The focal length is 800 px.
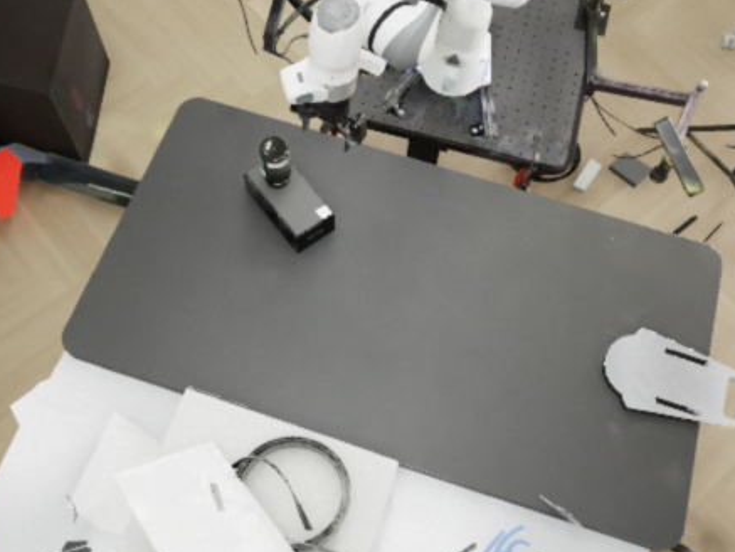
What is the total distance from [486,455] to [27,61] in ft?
5.770

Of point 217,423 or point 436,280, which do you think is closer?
point 217,423

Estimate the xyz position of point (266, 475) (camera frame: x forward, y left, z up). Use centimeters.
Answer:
(146.7, 18.5, -36.5)

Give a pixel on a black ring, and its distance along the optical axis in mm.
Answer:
[315,446], 1476 mm

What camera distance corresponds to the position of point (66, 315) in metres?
2.452

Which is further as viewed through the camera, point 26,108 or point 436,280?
point 26,108

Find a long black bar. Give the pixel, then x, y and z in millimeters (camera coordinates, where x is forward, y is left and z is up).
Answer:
(88, 182), at (2547, 889, 297)

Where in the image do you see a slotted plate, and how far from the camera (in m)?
(639, 391), 1.633 m

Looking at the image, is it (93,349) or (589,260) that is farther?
(589,260)

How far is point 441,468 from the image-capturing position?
157.1 cm

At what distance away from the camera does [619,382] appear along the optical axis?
5.378 feet

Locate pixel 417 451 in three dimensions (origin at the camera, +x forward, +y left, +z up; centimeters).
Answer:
(158.3, -9.9, -34.6)

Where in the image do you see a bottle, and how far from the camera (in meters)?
(274, 169), 1.650 meters

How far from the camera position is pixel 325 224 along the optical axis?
1.727m

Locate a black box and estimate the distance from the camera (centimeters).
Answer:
(323, 226), 172.8 centimeters

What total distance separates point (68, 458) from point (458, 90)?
1168 mm

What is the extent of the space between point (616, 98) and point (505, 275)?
1425 mm

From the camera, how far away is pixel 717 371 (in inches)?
65.31

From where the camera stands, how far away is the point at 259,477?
4.810ft

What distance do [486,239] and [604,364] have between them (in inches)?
14.49

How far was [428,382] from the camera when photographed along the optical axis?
164.3cm

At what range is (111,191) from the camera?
2.514 meters
